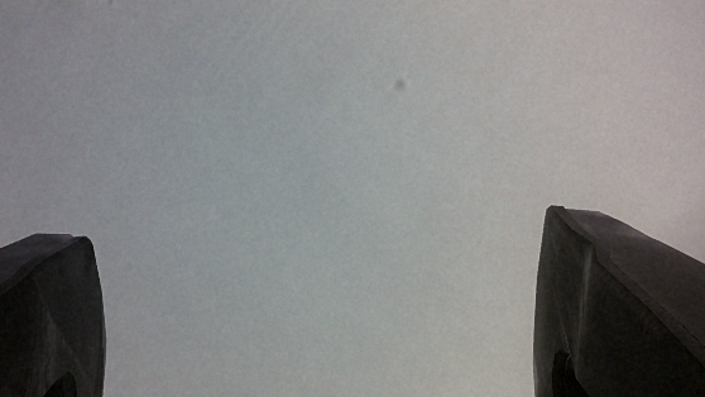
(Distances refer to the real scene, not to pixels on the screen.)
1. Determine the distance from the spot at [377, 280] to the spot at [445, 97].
1.4 inches
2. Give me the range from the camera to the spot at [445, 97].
8.0 inches
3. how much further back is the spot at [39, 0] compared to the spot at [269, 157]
2.2 inches
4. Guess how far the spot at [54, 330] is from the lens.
3.2 inches
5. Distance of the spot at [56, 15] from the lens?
10.7 inches
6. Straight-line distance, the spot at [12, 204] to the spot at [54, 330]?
7.3 inches
